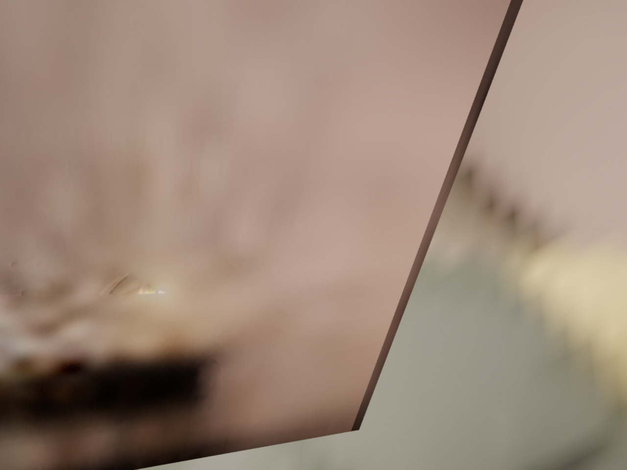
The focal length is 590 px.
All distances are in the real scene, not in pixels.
For the log: distance between the spot at pixel (358, 428) and the spot at pixel (417, 271)?
Answer: Around 106 centimeters.
Estimate depth: the spot at pixel (380, 369).
Answer: Around 294 centimeters.
I want the one farther from the camera, the spot at pixel (364, 401) or the spot at pixel (417, 271).
Answer: The spot at pixel (364, 401).
Between the spot at pixel (396, 322) and the spot at pixel (364, 401), how far is it?
Answer: Around 54 centimeters.
